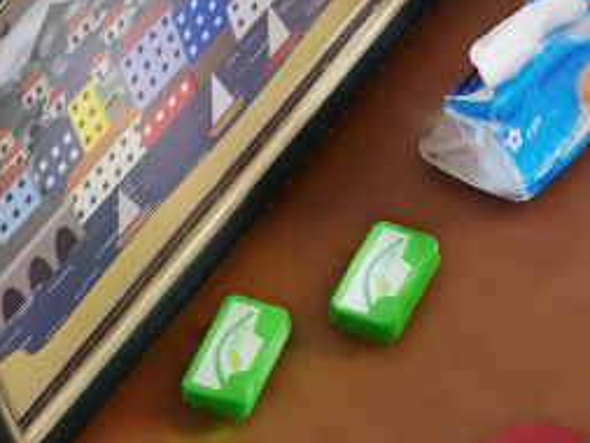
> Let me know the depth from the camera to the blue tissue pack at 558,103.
2.35 metres
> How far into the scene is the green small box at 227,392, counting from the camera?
2.24 metres
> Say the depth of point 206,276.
2.32 metres
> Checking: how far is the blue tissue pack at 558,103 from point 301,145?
0.19 metres
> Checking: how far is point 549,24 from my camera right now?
2.33 metres
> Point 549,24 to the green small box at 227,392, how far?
0.35 metres
